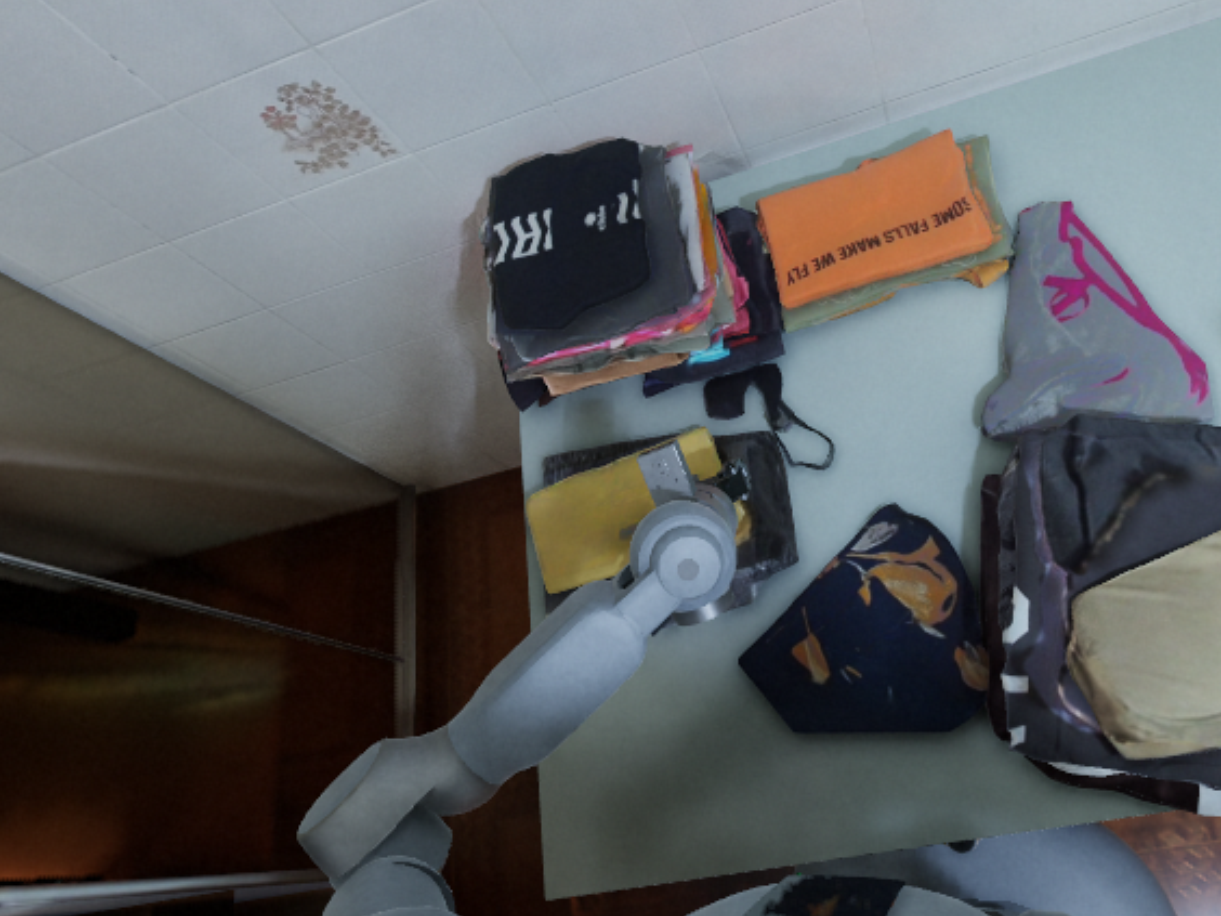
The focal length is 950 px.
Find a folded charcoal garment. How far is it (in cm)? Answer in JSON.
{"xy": [1137, 507], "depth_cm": 90.3}
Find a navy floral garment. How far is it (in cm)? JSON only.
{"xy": [845, 670], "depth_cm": 101.0}
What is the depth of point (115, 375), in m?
1.467
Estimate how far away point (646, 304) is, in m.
1.084
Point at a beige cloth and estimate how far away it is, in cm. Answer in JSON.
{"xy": [1198, 624], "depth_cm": 82.3}
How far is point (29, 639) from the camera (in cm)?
122.6
